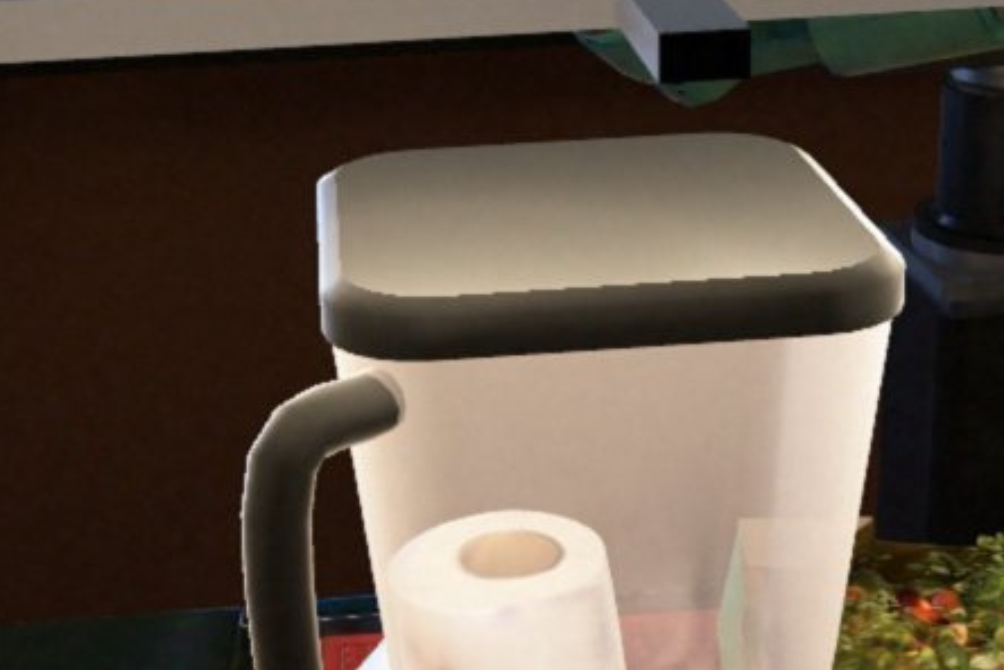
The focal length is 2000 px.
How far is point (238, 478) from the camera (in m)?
2.446
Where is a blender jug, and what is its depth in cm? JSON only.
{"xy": [661, 467], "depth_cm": 53.9}
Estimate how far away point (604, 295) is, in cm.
51.9
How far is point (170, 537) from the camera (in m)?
2.466
